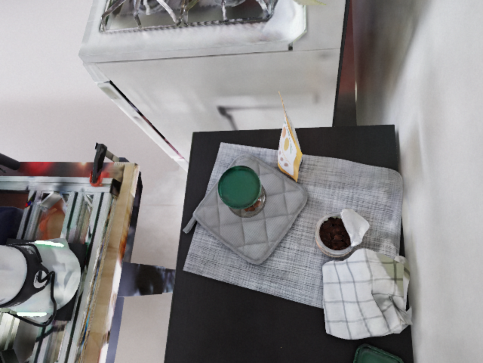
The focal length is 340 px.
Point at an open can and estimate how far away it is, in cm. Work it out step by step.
Pixel: (352, 219)
Opposite edges: (320, 250), (357, 213)
Size in the image = sqrt((357 - 320)^2 + (250 - 213)^2) = 52 px
True size: about 10.6 cm
Distance = focal length * true size / size in the image = 340 * 10.6 / 52 = 69.3 cm
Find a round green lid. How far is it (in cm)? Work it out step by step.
Pixel: (237, 188)
Opposite edges: (239, 165), (239, 209)
Size in the image = 209 - 165 = 44 px
True size: about 9.4 cm
Distance = focal length * true size / size in the image = 340 * 9.4 / 44 = 72.6 cm
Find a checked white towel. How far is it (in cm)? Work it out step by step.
Pixel: (361, 297)
Opposite edges: (364, 248), (369, 337)
Size in the image = sqrt((369 - 364)^2 + (337 - 248)^2) = 89 px
True size: about 17.0 cm
Distance = focal length * true size / size in the image = 340 * 17.0 / 89 = 64.9 cm
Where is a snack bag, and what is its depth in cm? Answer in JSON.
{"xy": [290, 159], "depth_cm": 69.6}
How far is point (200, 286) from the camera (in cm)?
76.0
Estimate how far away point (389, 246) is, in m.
0.703
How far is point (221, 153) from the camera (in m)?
0.851
